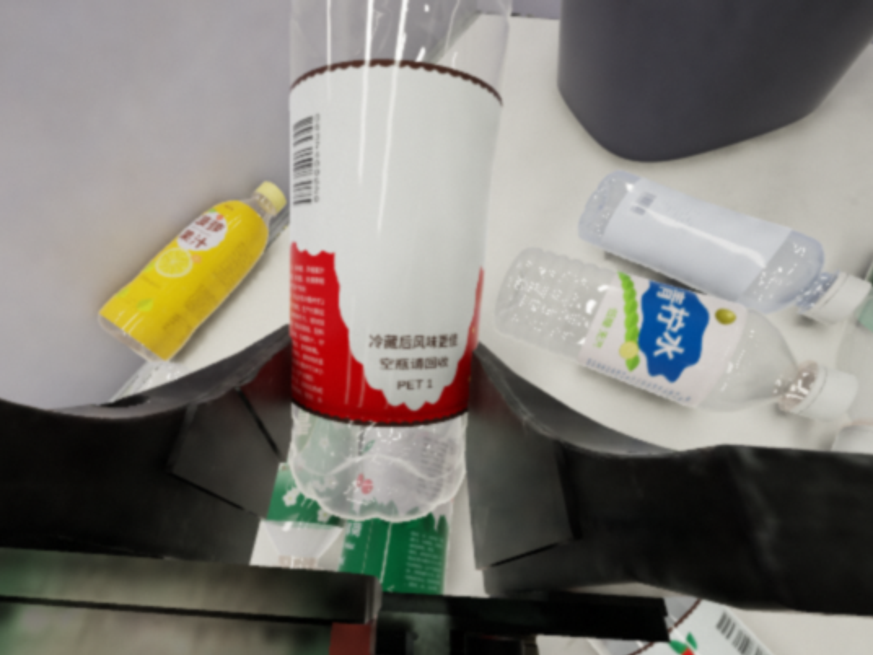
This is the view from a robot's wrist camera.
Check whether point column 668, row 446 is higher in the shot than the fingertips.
no

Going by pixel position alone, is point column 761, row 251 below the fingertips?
no

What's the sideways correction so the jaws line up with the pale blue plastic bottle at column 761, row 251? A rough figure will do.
23 centimeters to the right

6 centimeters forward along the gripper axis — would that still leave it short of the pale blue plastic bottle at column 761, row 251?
yes

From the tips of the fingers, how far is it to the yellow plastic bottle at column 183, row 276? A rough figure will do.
approx. 29 centimeters

